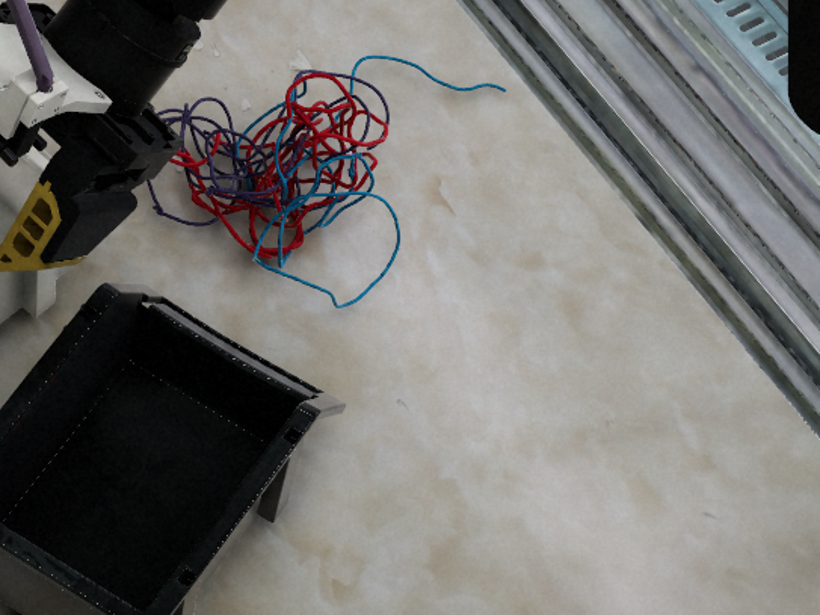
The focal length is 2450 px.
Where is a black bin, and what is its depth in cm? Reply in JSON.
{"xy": [132, 514], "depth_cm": 118.2}
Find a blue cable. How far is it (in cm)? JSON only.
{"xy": [320, 224], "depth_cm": 126.2}
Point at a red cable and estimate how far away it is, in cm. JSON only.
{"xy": [331, 133], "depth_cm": 123.2}
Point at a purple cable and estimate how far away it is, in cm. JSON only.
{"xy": [230, 177], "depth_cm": 125.8}
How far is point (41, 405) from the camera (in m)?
1.139
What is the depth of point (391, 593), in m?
1.176
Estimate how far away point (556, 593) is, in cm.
118.5
